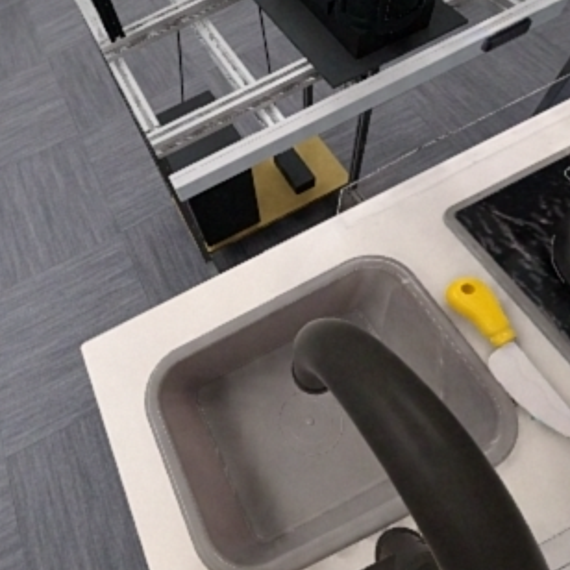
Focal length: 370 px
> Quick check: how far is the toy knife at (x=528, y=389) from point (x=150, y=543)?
28.7 centimeters
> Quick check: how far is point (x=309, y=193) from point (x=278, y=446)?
83.9 centimeters
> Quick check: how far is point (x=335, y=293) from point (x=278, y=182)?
80.6 centimeters
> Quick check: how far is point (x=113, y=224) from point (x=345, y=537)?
115.7 centimeters
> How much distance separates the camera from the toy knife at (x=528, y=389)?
27.6 centimeters
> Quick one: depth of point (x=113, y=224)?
116.4 centimeters
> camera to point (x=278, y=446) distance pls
32.5 centimeters
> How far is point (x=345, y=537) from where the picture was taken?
23.5 centimeters
